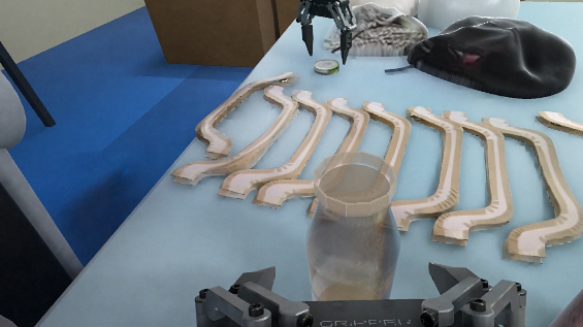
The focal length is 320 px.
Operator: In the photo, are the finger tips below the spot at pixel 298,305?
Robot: no
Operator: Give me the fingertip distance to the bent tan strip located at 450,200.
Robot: 8 inches
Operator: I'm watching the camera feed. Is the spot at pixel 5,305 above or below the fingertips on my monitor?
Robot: below
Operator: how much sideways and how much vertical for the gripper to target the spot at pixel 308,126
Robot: left 2 inches, up 5 inches
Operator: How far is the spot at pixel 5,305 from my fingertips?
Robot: 15 inches
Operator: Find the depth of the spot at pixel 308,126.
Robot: 20 inches
